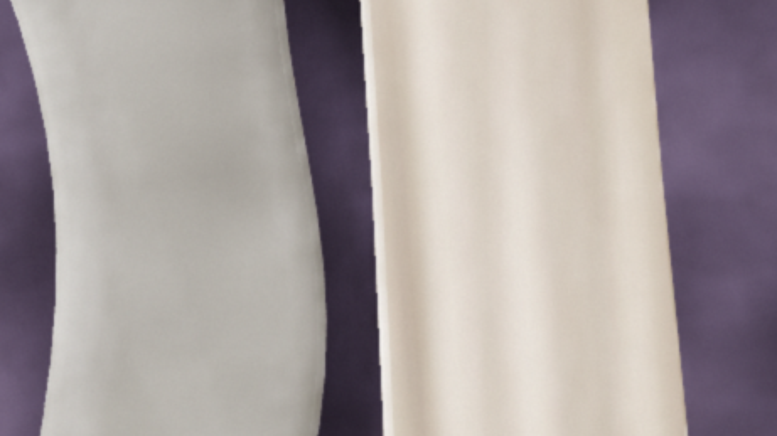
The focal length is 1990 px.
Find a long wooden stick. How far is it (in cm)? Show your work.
Location: (494, 91)
Endpoints: (382, 407), (684, 391)
Size in pixels = sqrt((684 - 382)^2 + (407 - 391)^2) = 302 px
Physical size: about 1.3 cm
Distance from the camera = focal length * physical size / size in pixels = 1990 * 1.3 / 302 = 8.6 cm
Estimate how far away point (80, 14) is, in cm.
19.1
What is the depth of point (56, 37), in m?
0.19
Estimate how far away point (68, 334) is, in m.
0.20
